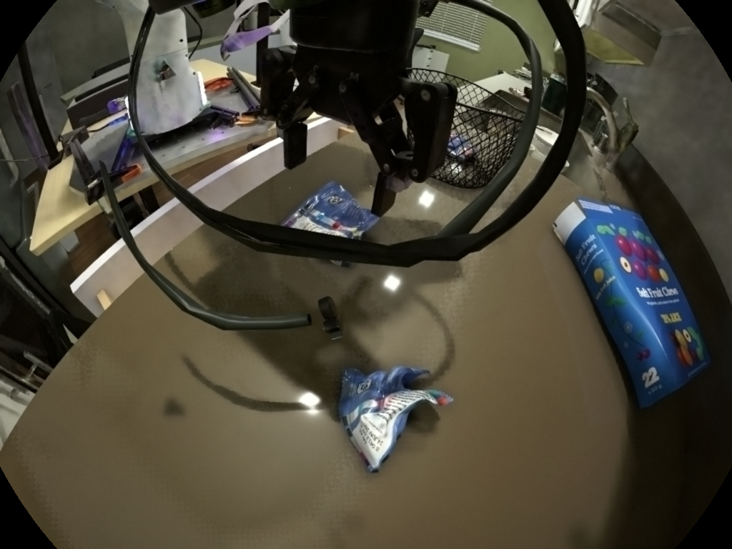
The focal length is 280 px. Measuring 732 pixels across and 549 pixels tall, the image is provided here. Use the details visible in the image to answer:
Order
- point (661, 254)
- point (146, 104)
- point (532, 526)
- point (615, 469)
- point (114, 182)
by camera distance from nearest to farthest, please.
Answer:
1. point (532, 526)
2. point (615, 469)
3. point (661, 254)
4. point (114, 182)
5. point (146, 104)

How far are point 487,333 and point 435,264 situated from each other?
0.077m

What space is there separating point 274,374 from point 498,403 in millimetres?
158

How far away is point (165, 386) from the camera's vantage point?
150 mm

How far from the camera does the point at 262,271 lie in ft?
0.718

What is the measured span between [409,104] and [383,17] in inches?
1.97

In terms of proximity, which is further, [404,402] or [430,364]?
[430,364]

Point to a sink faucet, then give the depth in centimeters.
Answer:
(621, 140), 52.7 centimeters

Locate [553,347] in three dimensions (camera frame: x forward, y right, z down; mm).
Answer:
(210, 167, 65)

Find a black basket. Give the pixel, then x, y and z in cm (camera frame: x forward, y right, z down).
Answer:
(482, 184), at (34.5, 15.5, -11.9)

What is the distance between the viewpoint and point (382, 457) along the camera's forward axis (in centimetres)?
13.3

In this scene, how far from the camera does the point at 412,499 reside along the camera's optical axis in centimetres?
13.2

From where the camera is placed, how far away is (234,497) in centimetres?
11.8

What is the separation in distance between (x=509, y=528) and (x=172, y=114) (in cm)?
68.1

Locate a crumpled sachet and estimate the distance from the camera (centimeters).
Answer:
(384,415), 13.8 centimeters

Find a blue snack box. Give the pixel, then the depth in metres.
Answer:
(629, 284), 0.205 metres

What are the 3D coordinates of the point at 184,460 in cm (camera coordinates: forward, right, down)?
(12.4, -11.2, 11.5)

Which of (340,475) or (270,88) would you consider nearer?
(340,475)

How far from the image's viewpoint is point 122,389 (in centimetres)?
13.8

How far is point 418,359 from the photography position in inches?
7.55

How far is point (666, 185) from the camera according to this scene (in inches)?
15.30
